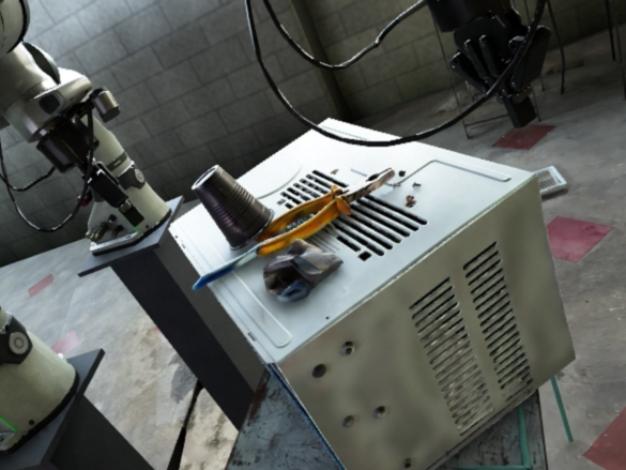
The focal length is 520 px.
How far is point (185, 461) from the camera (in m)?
2.04
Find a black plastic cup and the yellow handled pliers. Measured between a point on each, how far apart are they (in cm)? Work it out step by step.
Black plastic cup: pixel (249, 215), depth ≈ 67.3 cm
Yellow handled pliers: pixel (331, 206), depth ≈ 64.2 cm
Offset across the image ≈ 10.2 cm
Depth offset = 67.3 − 64.2 = 3.1 cm
Distance = √(offset across the image² + depth offset²) = √(10.2² + 3.1²) = 10.7 cm
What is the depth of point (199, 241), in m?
0.78
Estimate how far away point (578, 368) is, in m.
1.60
